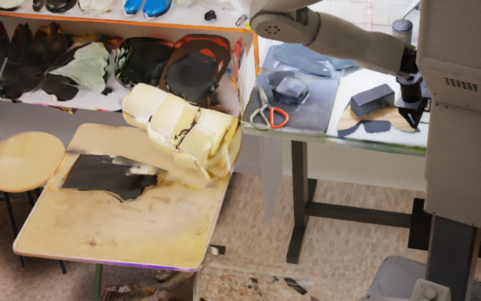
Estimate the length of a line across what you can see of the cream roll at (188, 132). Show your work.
Physical span ≈ 41.0 cm
Opposite edges: (123, 99), (235, 156)
Span in pixels = √((235 − 123)² + (156 − 99)²) = 126 px
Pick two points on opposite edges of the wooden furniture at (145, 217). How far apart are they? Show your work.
Physical span ≈ 59.8 cm
Opposite edges: (34, 205), (215, 225)
Span in pixels = √((215 − 34)² + (225 − 205)²) = 182 px
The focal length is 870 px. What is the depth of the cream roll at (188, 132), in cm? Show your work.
Depth = focal length × physical span / span in pixels = 870 × 41.0 / 126 = 283.1 cm
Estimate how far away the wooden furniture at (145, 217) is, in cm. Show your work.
Depth = focal length × physical span / span in pixels = 870 × 59.8 / 182 = 285.9 cm
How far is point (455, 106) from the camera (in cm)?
205.2
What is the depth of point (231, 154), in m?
2.847
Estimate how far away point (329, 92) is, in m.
2.746
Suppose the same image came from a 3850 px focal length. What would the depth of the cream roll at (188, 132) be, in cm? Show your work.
Depth = focal length × physical span / span in pixels = 3850 × 41.0 / 126 = 1252.8 cm
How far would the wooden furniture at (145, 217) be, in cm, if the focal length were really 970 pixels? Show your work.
Depth = focal length × physical span / span in pixels = 970 × 59.8 / 182 = 318.7 cm
